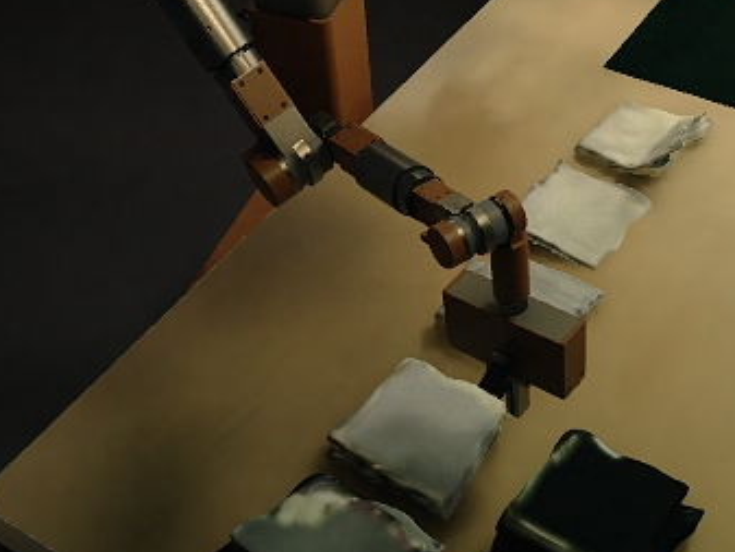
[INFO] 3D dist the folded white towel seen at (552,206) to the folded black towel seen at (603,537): 1.9 feet
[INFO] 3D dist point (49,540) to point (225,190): 5.4 feet
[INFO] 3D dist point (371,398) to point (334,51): 2.0 feet
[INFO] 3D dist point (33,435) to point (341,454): 4.0 feet
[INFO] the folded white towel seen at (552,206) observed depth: 5.5 feet
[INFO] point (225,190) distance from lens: 9.6 feet
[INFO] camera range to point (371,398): 4.8 feet
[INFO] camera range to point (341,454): 4.6 feet
